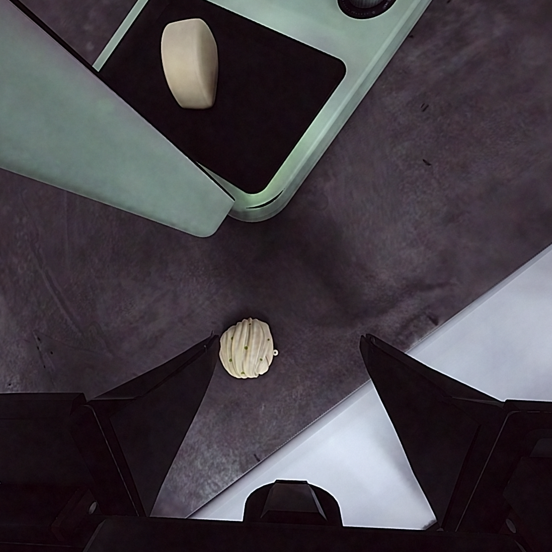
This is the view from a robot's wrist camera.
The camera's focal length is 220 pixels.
delta to the smooth cream white bun at x=197, y=44 (gripper frame) (centimeters; use signs: + is right and up and forward) ... (-7.5, 19.7, 11.8)
side offset from the gripper to the ridged white bun at x=254, y=355 (centimeters; positive means right) ... -2.9
the ridged white bun at x=254, y=355 depth from viewpoint (centimeters) ... 19.5
the ridged white bun at x=254, y=355 vertical misalignment, end effector frame (centimeters; positive means up) ... -4.9
the point at x=334, y=262 separation from fingertips (centimeters) ... 12.9
